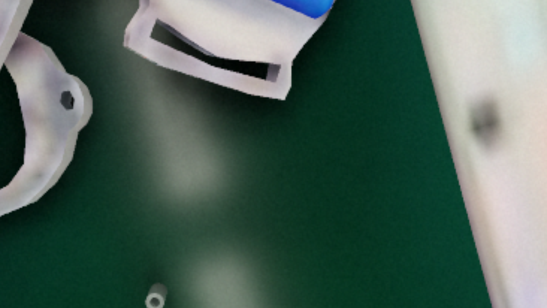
3D distance between the point at [223, 2] and the point at [251, 27]	1 centimetre
the point at [425, 59] distance from viewpoint	17 centimetres
lens-to-point at [251, 27] distance	14 centimetres
